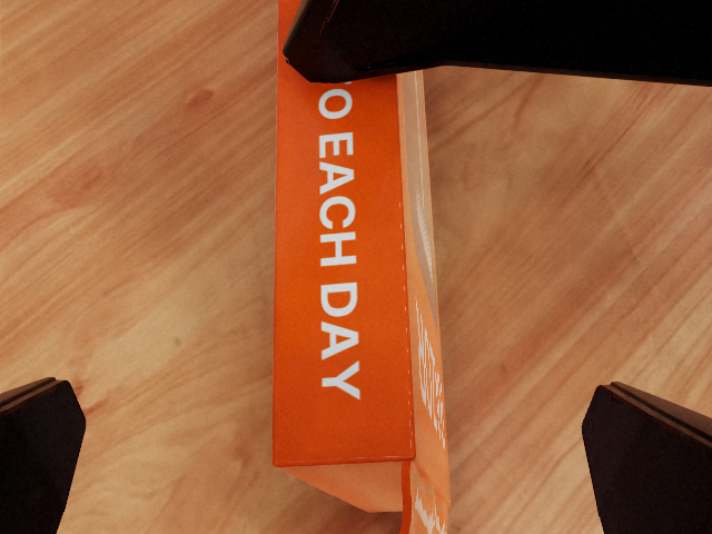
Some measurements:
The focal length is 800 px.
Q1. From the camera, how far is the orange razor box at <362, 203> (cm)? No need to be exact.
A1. Approximately 14 centimetres

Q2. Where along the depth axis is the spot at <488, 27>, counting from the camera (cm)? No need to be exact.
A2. Approximately 13 centimetres

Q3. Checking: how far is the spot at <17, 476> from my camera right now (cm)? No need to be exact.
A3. Approximately 10 centimetres

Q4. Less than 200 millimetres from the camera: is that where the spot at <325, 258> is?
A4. Yes

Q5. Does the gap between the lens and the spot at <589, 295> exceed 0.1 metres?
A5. Yes

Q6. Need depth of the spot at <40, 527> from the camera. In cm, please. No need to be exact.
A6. Approximately 10 centimetres

